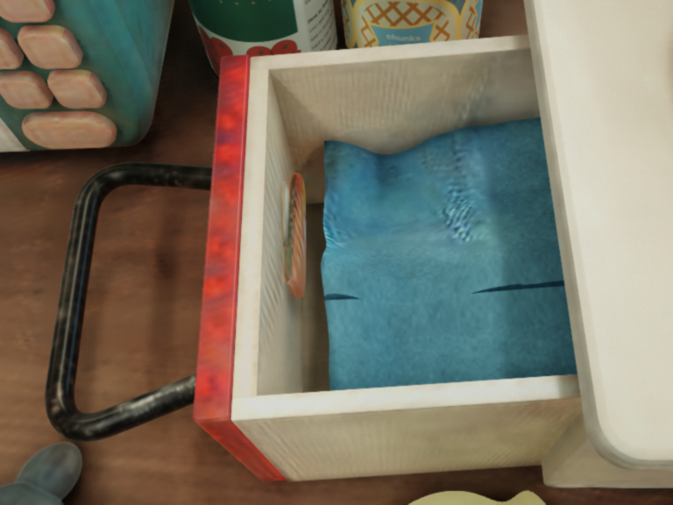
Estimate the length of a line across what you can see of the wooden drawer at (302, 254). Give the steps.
Physical size ≈ 13.2 cm
Edge pixels: (288, 54), (318, 479)
Size in the image = sqrt((318 - 288)^2 + (479 - 54)^2) = 426 px
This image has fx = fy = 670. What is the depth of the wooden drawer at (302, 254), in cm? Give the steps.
Depth = focal length * physical size / size in the image = 670 * 13.2 / 426 = 20.8 cm
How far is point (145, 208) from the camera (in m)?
0.288
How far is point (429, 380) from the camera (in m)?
0.202
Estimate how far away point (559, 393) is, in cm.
15.6
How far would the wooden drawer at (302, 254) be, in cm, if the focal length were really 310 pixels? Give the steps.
Depth = focal length * physical size / size in the image = 310 * 13.2 / 426 = 9.6 cm
